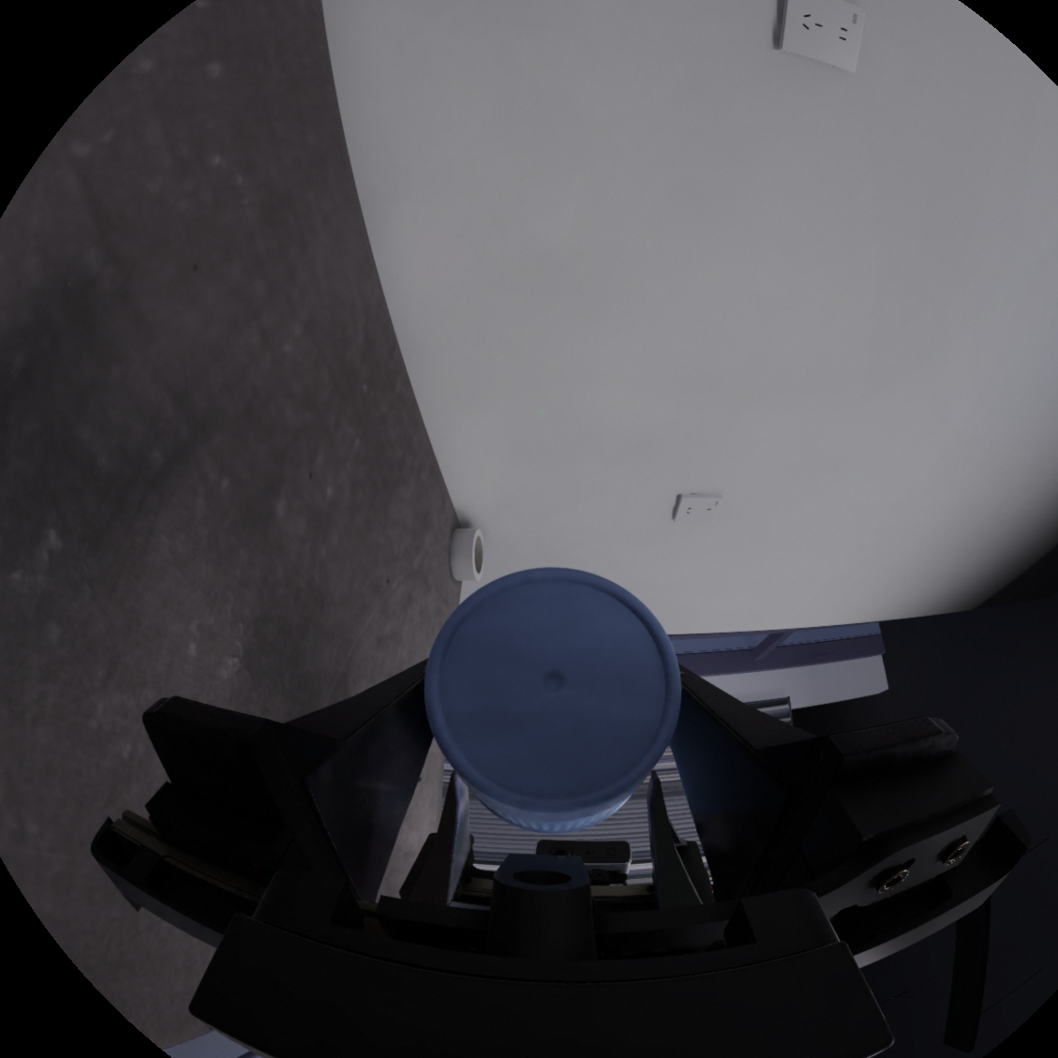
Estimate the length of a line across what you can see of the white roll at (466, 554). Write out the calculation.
Actual size ≈ 10.6 cm
Edge pixels: (466, 528), (466, 580)
Size in pixels = 580 − 528 = 52 px
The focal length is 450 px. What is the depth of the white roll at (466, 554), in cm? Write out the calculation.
Distance from the camera = focal length × actual size ÷ size in pixels = 450 × 10.6 ÷ 52 = 91.7 cm
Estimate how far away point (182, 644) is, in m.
0.206
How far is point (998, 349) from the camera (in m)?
0.490
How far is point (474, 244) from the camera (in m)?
0.451
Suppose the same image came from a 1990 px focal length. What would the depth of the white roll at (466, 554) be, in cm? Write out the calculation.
Distance from the camera = focal length × actual size ÷ size in pixels = 1990 × 10.6 ÷ 52 = 405.7 cm
